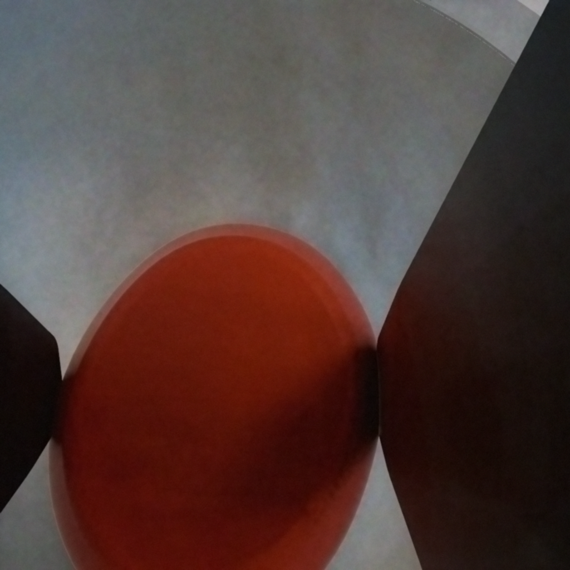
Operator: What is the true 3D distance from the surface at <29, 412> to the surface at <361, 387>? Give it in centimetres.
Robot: I get 4.1 centimetres.
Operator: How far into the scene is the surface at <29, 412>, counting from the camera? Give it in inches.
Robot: Its depth is about 3.1 inches.
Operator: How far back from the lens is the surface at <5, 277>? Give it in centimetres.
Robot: Roughly 14.1 centimetres from the viewpoint.
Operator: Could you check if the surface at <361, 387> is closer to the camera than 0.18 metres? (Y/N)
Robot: Y.
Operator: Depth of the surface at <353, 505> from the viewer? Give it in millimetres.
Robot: It's roughly 83 millimetres from the lens.
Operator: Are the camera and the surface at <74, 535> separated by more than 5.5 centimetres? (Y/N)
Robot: Y.
